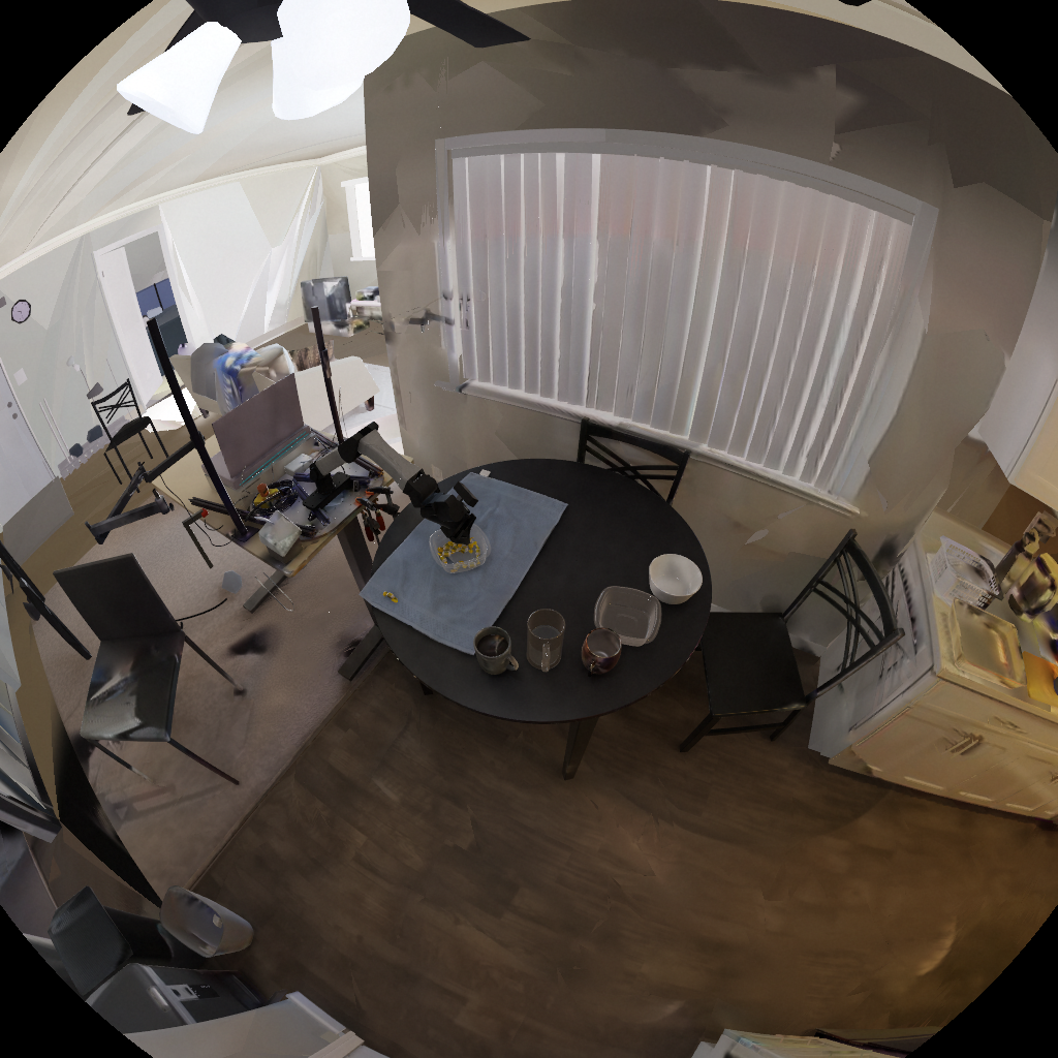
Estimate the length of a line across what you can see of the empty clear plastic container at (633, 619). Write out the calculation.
Real span ≈ 18.3 cm
Opposite edges: (595, 604), (659, 626)
Span in the image = √((659 − 595)² + (626 − 604)²) = 68 px
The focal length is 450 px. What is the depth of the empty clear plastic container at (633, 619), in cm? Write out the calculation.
Depth = focal length × real span / span in the image = 450 × 18.3 / 68 = 121.1 cm
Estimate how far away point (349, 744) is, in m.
1.61
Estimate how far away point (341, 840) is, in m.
1.31
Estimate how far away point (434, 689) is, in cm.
104.4
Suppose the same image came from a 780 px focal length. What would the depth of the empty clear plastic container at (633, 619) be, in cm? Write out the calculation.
Depth = focal length × real span / span in the image = 780 × 18.3 / 68 = 209.9 cm
